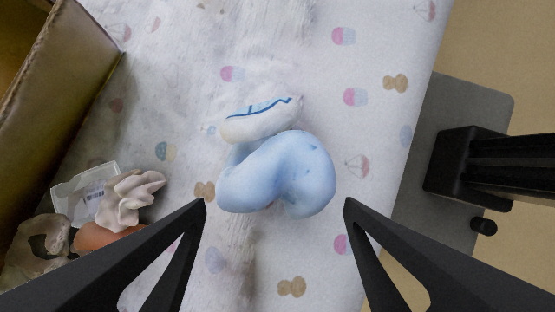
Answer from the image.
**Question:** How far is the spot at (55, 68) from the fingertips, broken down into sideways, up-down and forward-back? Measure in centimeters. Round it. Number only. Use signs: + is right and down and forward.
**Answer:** [-16, -7, 7]

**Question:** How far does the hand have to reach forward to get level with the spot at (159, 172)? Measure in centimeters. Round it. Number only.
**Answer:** 8

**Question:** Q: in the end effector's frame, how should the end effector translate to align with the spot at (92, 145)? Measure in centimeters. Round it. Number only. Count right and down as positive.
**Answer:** [-19, 0]

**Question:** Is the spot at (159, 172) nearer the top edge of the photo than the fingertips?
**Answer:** yes

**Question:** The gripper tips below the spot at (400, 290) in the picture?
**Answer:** no

